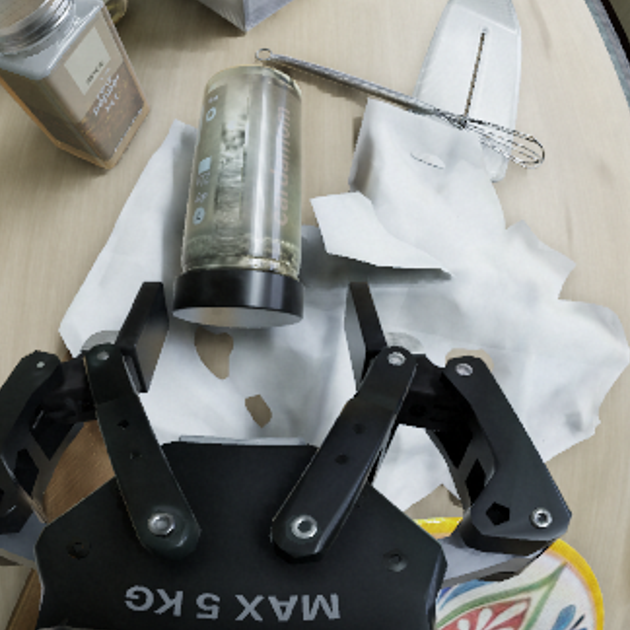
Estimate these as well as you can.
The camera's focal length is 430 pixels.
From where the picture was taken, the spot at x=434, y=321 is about 19.0 cm away.
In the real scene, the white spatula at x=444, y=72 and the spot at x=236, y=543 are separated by 24.8 cm, point to point.
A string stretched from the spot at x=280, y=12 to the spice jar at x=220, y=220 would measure 16.5 cm.
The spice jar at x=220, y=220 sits 14.7 cm from the camera.
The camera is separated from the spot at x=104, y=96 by 15.4 cm.
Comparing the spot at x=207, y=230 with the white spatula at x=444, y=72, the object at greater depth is the white spatula at x=444, y=72.
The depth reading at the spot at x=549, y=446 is 19.5 cm.
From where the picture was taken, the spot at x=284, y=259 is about 15.4 cm away.
